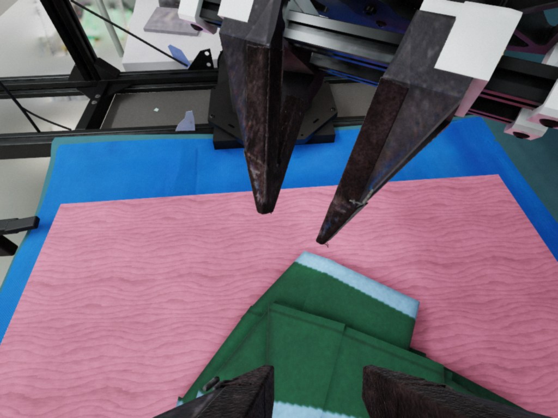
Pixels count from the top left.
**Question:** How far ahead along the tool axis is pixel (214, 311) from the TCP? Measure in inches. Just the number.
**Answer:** 5

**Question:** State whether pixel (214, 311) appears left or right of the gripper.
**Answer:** left

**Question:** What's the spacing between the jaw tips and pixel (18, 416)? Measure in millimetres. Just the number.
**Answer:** 217

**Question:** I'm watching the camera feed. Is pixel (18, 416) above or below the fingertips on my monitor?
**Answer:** Below.

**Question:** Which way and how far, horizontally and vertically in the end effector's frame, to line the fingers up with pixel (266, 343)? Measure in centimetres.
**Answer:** 2 left, 4 down

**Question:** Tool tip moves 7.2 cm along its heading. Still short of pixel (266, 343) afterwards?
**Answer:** Yes.

